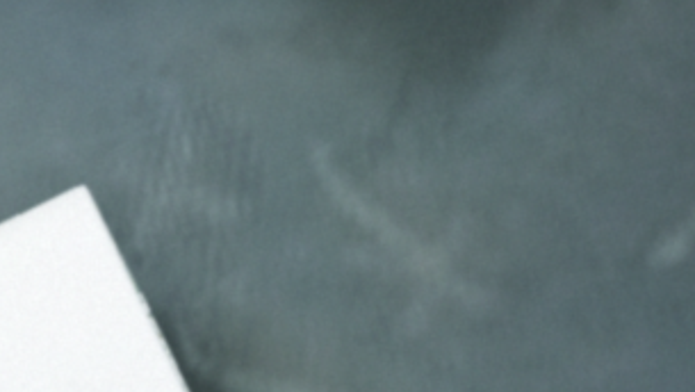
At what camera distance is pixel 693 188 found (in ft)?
0.758

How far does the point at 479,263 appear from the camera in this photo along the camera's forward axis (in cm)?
22.9

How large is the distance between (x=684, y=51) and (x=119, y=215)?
83 millimetres

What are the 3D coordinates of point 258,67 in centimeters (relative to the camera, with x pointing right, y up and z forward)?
(-1.3, 1.9, 24.3)

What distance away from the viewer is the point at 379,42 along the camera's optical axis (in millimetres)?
243

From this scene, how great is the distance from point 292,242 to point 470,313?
1.03 inches

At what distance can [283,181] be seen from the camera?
235mm

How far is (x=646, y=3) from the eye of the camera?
9.56 inches

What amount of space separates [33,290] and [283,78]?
0.065 m

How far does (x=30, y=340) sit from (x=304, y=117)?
6.6cm

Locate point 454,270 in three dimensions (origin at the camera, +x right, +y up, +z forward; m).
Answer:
(0.014, -0.010, 0.229)

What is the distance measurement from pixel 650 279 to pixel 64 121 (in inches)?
3.36

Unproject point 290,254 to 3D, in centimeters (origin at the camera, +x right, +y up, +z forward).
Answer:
(-0.8, -0.8, 23.1)

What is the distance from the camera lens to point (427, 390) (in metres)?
0.222

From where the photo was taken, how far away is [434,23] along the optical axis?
24.4cm

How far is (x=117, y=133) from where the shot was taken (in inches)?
9.45

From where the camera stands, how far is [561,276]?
0.746 feet
